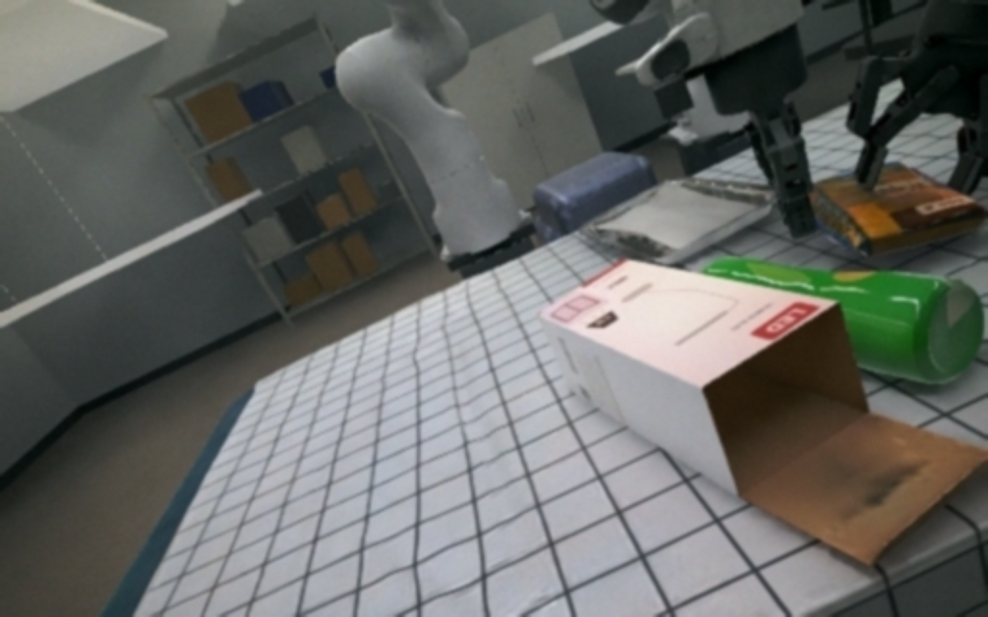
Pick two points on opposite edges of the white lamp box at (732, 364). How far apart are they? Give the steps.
Real size ~ 26.4 cm
Edges: (594, 278), (951, 500)
Apparent size = sqrt((951 - 594)**2 + (500 - 278)**2) = 420 px
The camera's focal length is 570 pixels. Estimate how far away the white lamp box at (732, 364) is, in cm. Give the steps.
Distance from the camera = focal length * real size / apparent size = 570 * 26.4 / 420 = 35.8 cm
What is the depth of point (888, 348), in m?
0.34
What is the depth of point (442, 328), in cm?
78.2
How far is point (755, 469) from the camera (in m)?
0.34
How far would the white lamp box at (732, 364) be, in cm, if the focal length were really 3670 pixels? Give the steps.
Distance from the camera = focal length * real size / apparent size = 3670 * 26.4 / 420 = 230.7 cm
